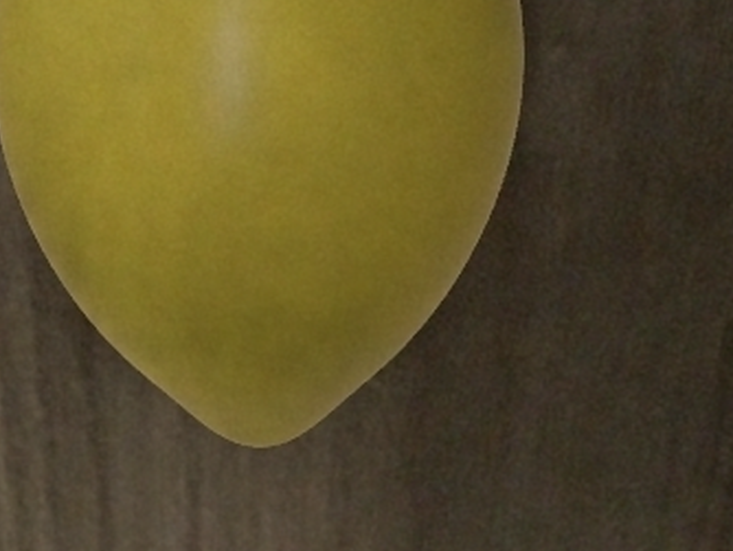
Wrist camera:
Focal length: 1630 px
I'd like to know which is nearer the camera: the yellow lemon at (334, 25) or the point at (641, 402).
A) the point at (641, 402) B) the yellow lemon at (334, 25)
B
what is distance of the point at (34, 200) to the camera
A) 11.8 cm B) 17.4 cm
B
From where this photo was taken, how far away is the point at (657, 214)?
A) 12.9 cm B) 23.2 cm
B
